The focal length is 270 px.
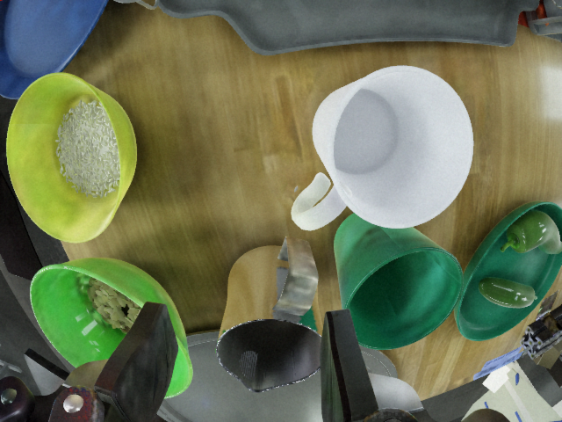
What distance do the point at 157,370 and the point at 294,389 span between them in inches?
11.63

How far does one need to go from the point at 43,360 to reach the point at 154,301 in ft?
1.43

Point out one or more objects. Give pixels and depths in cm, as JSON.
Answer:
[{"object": "green vegetable", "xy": [525, 228], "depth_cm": 18.0}, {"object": "metal pitcher", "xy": [268, 329], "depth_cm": 21.3}, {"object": "yellow bowl", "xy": [74, 215], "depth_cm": 17.7}, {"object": "seeds", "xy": [91, 293], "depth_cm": 21.4}, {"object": "white rice", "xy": [94, 132], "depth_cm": 17.2}, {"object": "white cup", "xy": [414, 153], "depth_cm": 15.6}]

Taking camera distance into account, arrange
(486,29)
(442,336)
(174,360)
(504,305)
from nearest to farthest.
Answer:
(174,360)
(486,29)
(504,305)
(442,336)

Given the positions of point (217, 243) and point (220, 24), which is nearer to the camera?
point (220, 24)

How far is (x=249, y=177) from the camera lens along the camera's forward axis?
0.638ft

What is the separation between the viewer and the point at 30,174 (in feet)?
0.51

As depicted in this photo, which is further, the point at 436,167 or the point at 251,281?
the point at 251,281

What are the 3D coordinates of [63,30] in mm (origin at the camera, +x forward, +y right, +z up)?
(140, -179, 148)

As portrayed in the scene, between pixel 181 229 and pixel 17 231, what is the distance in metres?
1.63

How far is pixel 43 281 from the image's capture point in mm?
161

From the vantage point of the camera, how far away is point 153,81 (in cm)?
16.6

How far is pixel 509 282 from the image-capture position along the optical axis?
219 millimetres

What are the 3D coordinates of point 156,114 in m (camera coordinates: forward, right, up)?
(0.175, -0.089, 0.069)

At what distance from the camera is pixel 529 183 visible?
19.7cm

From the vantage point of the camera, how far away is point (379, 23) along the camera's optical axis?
13.5 centimetres

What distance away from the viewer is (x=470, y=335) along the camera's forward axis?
248 mm

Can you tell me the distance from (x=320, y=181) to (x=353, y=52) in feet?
0.31
